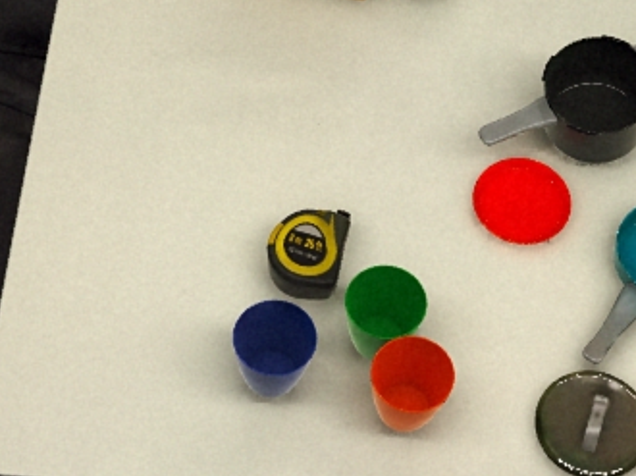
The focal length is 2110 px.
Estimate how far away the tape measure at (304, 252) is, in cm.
206.3
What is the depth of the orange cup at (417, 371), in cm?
190.1
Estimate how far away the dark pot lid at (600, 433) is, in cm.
202.0
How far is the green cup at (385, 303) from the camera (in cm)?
205.9
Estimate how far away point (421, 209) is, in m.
2.130
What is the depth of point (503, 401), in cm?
202.7
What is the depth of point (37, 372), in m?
1.976
